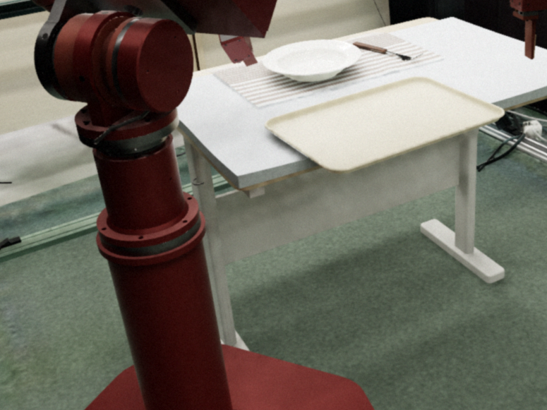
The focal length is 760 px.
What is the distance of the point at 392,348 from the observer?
1824mm

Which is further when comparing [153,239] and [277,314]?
[277,314]

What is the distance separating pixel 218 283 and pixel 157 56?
958 mm

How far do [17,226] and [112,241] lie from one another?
167.2 cm

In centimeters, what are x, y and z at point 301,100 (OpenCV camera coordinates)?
(5.6, -21.0, 152.5)

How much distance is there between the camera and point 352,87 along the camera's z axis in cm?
156.2

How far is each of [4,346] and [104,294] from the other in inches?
11.33

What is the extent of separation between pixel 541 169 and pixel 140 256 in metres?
1.877

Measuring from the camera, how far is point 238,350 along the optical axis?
151.8 cm

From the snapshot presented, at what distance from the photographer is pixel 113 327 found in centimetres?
201.7

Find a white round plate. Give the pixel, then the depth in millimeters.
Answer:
(333, 60), 1671 millimeters

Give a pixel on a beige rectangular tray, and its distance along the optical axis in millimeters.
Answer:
(361, 139), 1327 millimeters

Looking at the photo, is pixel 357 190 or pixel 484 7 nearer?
pixel 357 190

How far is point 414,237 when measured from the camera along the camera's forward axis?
2232 millimetres

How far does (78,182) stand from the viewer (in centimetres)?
277.1

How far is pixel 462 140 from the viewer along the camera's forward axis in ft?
6.340

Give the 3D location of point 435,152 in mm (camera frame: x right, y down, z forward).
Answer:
(414, -134, 1927)

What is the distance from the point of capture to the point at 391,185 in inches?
75.24

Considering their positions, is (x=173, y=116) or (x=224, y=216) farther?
(x=224, y=216)
